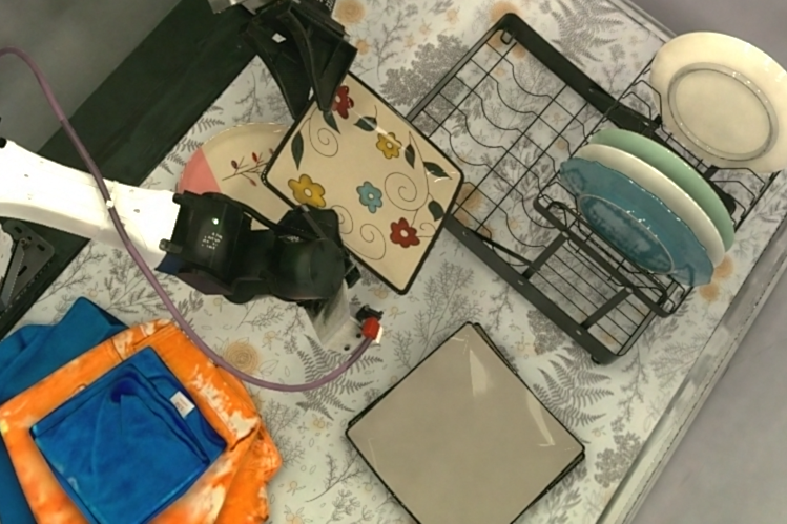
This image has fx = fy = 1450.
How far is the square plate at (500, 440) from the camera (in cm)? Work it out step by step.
Real span: about 21.7 cm
Edges: (402, 377), (525, 511)
Apparent span = sqrt((525 - 402)^2 + (511 - 377)^2) = 182 px
Depth = focal length * real span / apparent span = 1450 * 21.7 / 182 = 172.9 cm
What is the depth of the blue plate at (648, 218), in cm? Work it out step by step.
Real span: about 20.9 cm
Edges: (564, 161), (710, 283)
Apparent span = sqrt((710 - 564)^2 + (283 - 161)^2) = 190 px
Depth = focal length * real span / apparent span = 1450 * 20.9 / 190 = 159.5 cm
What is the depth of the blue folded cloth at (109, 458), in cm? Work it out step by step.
Real span: about 17.0 cm
Edges: (65, 492), (192, 397)
Apparent span = sqrt((192 - 65)^2 + (492 - 397)^2) = 159 px
Depth = focal length * real span / apparent span = 1450 * 17.0 / 159 = 155.0 cm
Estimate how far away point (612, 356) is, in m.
1.805
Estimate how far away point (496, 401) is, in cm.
178.7
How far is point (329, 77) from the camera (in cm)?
160.8
